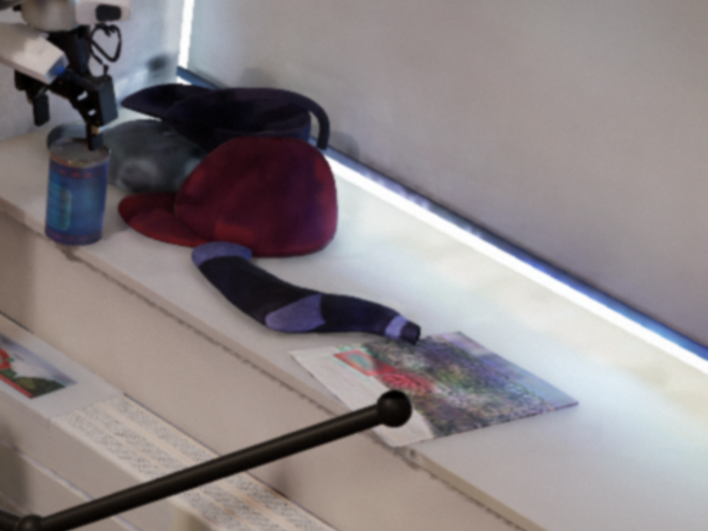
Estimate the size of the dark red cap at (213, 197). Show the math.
True size ~ 27.5 cm
Edge pixels: (123, 197), (338, 197)
Apparent size = 338 - 123 = 215 px
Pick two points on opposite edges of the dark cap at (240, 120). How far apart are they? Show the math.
True size ~ 23.9 cm
Edge pixels: (148, 116), (329, 125)
Apparent size = sqrt((329 - 148)**2 + (125 - 116)**2) = 181 px
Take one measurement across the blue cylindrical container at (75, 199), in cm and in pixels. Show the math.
True size ~ 7.3 cm
Edge pixels: (46, 204), (104, 209)
Apparent size = sqrt((104 - 46)**2 + (209 - 204)**2) = 58 px
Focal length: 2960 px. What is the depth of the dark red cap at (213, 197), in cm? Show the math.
Depth = focal length * true size / apparent size = 2960 * 27.5 / 215 = 378.6 cm
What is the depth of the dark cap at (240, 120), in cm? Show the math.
Depth = focal length * true size / apparent size = 2960 * 23.9 / 181 = 390.9 cm
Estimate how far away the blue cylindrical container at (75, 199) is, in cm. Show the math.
Depth = focal length * true size / apparent size = 2960 * 7.3 / 58 = 372.6 cm
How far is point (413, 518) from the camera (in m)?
3.350
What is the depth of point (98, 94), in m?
3.520
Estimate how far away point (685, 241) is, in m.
3.469
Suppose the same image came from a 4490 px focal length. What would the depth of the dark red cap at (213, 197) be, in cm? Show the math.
Depth = focal length * true size / apparent size = 4490 * 27.5 / 215 = 574.3 cm
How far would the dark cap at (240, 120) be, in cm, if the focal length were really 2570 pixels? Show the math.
Depth = focal length * true size / apparent size = 2570 * 23.9 / 181 = 339.4 cm
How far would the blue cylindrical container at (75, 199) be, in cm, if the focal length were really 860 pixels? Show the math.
Depth = focal length * true size / apparent size = 860 * 7.3 / 58 = 108.2 cm
